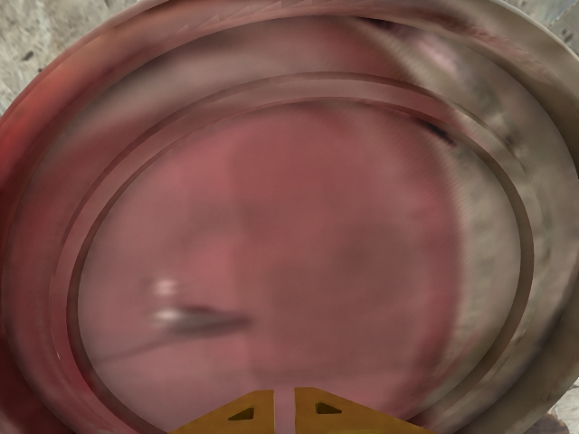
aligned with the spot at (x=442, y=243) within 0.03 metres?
no
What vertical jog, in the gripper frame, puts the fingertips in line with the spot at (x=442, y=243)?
up: 0.028 metres
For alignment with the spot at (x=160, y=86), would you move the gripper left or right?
left
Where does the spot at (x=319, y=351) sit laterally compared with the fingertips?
right: 0.010 metres
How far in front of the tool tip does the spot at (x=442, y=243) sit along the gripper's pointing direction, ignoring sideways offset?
0.019 metres
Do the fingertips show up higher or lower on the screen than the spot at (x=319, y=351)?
lower
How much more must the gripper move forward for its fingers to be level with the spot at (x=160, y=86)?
0.008 metres
